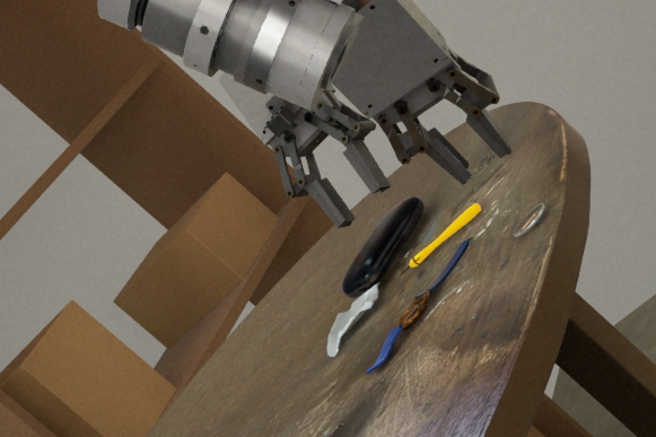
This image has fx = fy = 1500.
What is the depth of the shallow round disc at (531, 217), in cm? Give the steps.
Actual span ≈ 3.7 cm
Edge pixels: (513, 235), (544, 205)
Apparent span = √((544 - 513)² + (235 - 205)²) = 43 px
Distance from the camera = focal length × actual span / apparent span = 1500 × 3.7 / 43 = 129.1 cm
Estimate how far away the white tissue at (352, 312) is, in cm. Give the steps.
Actual span ≈ 7.8 cm
Edge pixels: (327, 347), (372, 286)
Apparent span = √((372 - 327)² + (347 - 286)²) = 76 px
Distance from the camera = focal length × actual span / apparent span = 1500 × 7.8 / 76 = 153.9 cm
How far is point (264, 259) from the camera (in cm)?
294.7
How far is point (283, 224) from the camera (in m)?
3.06
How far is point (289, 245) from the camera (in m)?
3.27
